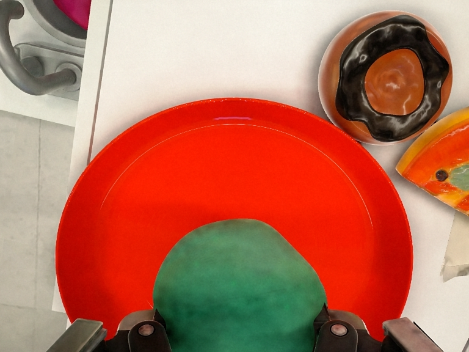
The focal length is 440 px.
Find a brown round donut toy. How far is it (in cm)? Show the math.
Location: (391, 95)
Edge pixels: (385, 10), (385, 145)
Size in the image = 145 − 10 = 135 px
Real size ≈ 5.8 cm
Distance = focal length × real size / size in the image = 440 × 5.8 / 135 = 18.9 cm
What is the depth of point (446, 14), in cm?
20.5
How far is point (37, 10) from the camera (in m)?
0.553
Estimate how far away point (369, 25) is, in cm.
18.6
